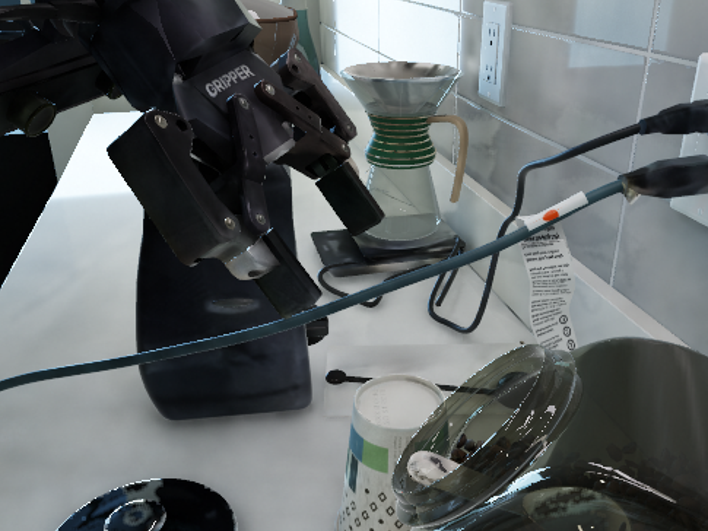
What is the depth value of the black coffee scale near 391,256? 853 mm
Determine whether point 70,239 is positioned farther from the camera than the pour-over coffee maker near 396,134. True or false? True
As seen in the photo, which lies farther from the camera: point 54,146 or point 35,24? Point 54,146
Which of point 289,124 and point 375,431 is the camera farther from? Point 375,431
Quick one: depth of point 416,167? 851 mm
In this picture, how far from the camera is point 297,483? 530 mm
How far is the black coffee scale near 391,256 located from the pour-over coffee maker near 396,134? 153 mm
